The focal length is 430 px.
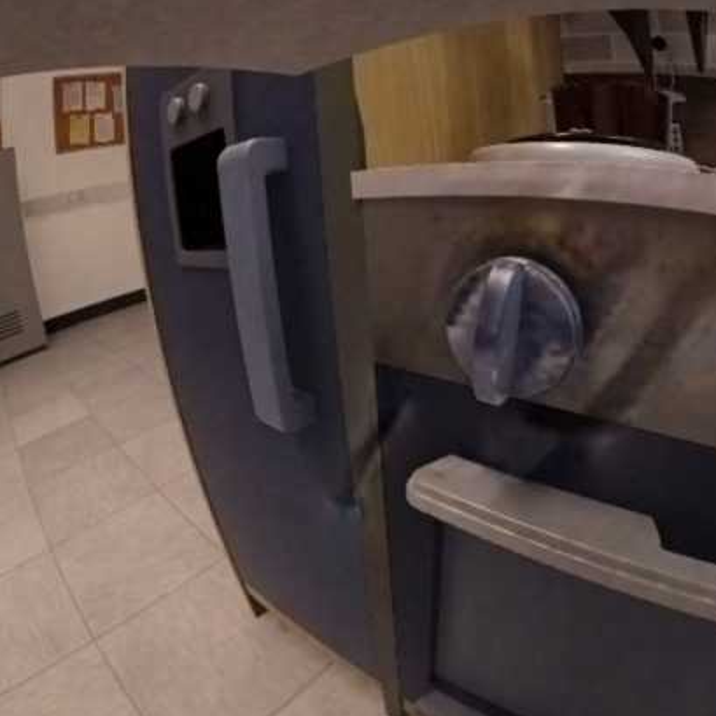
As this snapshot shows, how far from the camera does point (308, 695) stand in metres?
0.46

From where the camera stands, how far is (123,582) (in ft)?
2.13

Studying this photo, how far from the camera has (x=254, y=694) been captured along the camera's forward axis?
462 millimetres

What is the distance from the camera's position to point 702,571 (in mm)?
107

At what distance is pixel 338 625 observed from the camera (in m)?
0.38

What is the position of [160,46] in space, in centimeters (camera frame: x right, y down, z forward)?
(-3.8, -5.8, 6.0)

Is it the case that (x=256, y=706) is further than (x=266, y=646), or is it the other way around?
(x=266, y=646)

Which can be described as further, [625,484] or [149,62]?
[625,484]

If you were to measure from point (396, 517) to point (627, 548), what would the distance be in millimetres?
146

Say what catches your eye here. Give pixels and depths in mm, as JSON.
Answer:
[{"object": "blue fridge door", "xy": [216, 258], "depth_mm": 280}, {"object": "control knob", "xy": [512, 321], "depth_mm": 141}, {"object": "oven door", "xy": [561, 639], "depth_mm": 209}]

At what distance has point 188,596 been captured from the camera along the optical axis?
0.63 metres

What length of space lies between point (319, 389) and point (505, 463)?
0.12 metres

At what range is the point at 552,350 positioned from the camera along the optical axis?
142 millimetres

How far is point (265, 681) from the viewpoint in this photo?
48.2 cm

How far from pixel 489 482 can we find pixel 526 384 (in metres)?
0.05

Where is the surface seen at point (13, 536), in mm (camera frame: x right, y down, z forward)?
(-825, 421, 729)

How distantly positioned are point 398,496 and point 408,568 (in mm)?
63

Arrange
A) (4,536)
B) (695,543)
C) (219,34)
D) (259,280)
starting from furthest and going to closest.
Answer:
1. (4,536)
2. (259,280)
3. (695,543)
4. (219,34)
